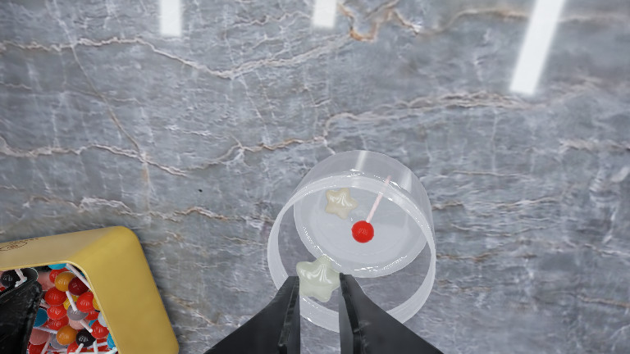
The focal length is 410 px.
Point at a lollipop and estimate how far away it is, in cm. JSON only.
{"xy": [359, 230], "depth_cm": 23.6}
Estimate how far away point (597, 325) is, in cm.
24.1
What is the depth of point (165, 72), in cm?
24.9
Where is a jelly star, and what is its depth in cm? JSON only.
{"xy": [314, 277], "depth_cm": 16.1}
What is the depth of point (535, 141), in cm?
21.7
